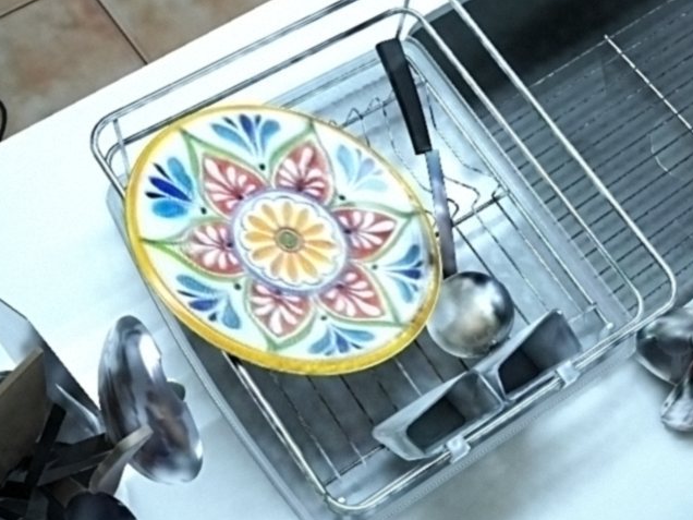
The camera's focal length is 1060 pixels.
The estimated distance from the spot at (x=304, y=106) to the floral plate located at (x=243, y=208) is 19.2 centimetres.
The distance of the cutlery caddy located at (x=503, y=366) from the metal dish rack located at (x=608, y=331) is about 11.3 centimetres.
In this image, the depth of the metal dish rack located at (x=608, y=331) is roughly 93.0 centimetres.
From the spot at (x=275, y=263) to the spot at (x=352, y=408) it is 15.0 centimetres.
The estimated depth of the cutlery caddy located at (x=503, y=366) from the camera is 88.3 centimetres.
